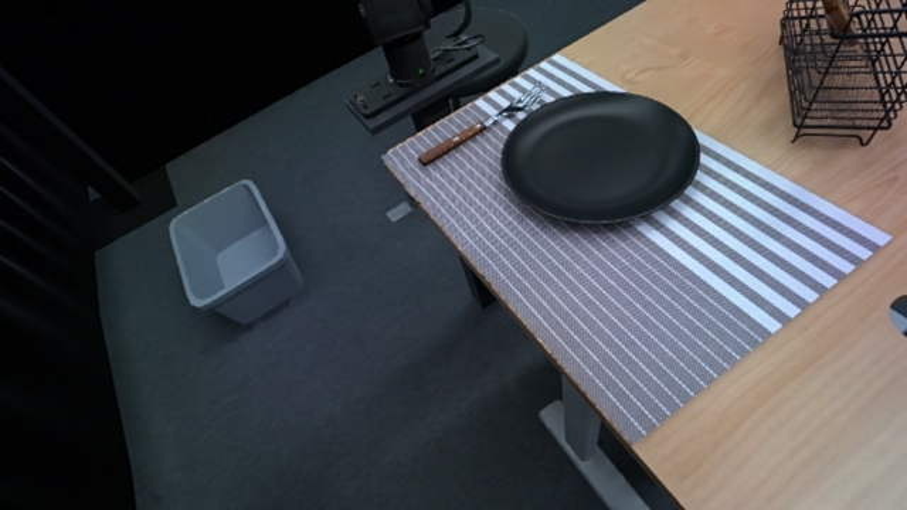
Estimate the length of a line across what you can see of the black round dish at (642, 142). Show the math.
Physical size ≈ 21.1 cm
Edge pixels: (500, 157), (699, 157)
Size in the image = 699 - 500 = 199 px
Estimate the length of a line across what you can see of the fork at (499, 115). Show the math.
Physical size ≈ 19.6 cm
Edge pixels: (421, 164), (543, 89)
Size in the image = √((543 - 421)² + (164 - 89)²) = 143 px
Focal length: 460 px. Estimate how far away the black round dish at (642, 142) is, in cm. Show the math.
Depth = focal length · physical size / size in the image = 460 · 21.1 / 199 = 48.8 cm
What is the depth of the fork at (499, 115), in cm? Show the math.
Depth = focal length · physical size / size in the image = 460 · 19.6 / 143 = 63.0 cm
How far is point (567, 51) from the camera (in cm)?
67.1
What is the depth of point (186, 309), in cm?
140.6
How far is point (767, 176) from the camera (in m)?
0.472
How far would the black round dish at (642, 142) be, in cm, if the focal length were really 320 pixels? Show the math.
Depth = focal length · physical size / size in the image = 320 · 21.1 / 199 = 33.9 cm
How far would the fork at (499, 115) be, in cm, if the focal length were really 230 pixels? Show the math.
Depth = focal length · physical size / size in the image = 230 · 19.6 / 143 = 31.5 cm
